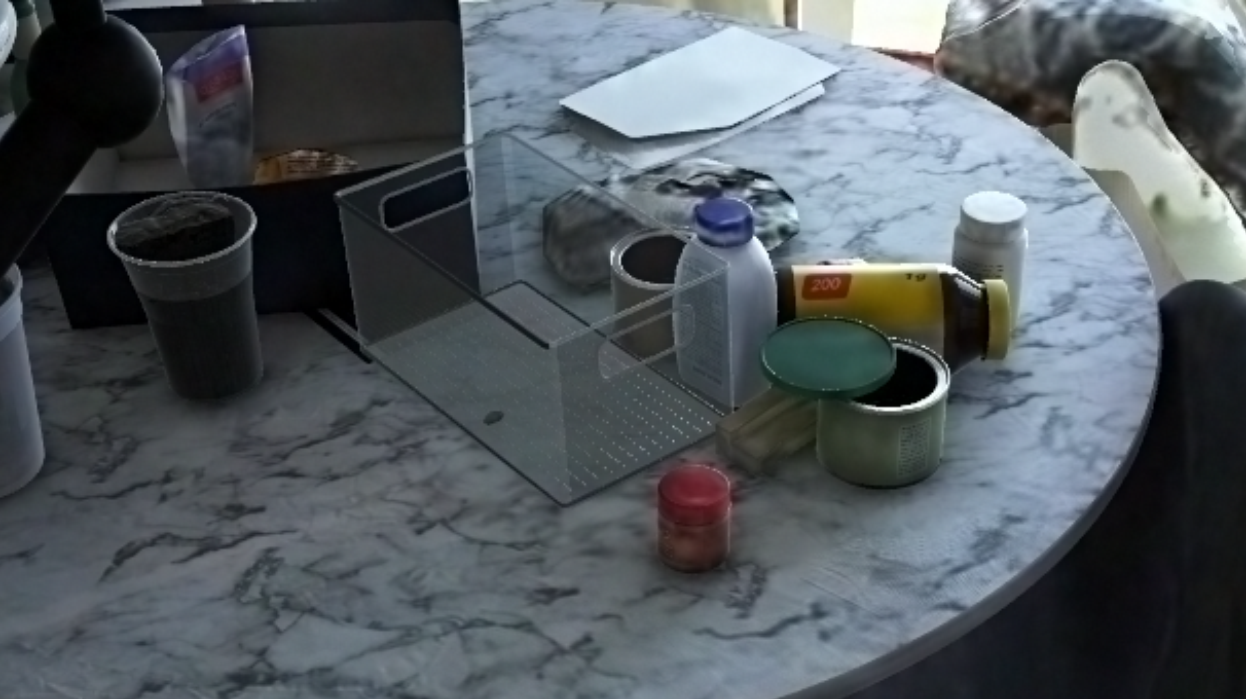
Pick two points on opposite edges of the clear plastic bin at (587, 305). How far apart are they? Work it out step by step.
Real span: about 19.2 cm
Edge pixels: (444, 419), (618, 195)
Span in pixels = sqrt((618 - 444)^2 + (419 - 195)^2) = 284 px
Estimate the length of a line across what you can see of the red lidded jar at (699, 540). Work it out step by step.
Real span: about 4.5 cm
Edge pixels: (656, 540), (729, 540)
Span in pixels = 729 - 656 = 73 px
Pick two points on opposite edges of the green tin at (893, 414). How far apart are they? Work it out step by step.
Real span: about 8.0 cm
Edge pixels: (818, 406), (943, 420)
Span in pixels = sqrt((943 - 818)^2 + (420 - 406)^2) = 126 px
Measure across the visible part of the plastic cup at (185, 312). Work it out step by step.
Real span: about 14.1 cm
Edge pixels: (180, 193), (189, 400)
Span in pixels = sqrt((189 - 180)^2 + (400 - 193)^2) = 207 px
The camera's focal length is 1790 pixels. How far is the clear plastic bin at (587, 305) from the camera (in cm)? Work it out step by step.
Distance = focal length * real span / span in pixels = 1790 * 19.2 / 284 = 121.0 cm
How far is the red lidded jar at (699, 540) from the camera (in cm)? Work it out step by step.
Distance = focal length * real span / span in pixels = 1790 * 4.5 / 73 = 110.3 cm
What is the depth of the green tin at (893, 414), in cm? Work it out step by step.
Distance = focal length * real span / span in pixels = 1790 * 8.0 / 126 = 113.7 cm
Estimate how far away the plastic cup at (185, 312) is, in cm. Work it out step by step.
Distance = focal length * real span / span in pixels = 1790 * 14.1 / 207 = 121.9 cm
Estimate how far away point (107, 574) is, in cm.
111.0
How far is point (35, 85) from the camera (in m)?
0.498
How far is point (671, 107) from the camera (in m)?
1.563
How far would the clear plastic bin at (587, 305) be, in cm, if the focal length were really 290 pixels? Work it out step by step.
Distance = focal length * real span / span in pixels = 290 * 19.2 / 284 = 19.6 cm
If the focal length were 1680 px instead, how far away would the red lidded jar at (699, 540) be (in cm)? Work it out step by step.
Distance = focal length * real span / span in pixels = 1680 * 4.5 / 73 = 103.6 cm
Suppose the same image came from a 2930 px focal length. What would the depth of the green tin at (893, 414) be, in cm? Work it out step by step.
Distance = focal length * real span / span in pixels = 2930 * 8.0 / 126 = 186.0 cm
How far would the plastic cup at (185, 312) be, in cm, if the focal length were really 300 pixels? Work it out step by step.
Distance = focal length * real span / span in pixels = 300 * 14.1 / 207 = 20.4 cm
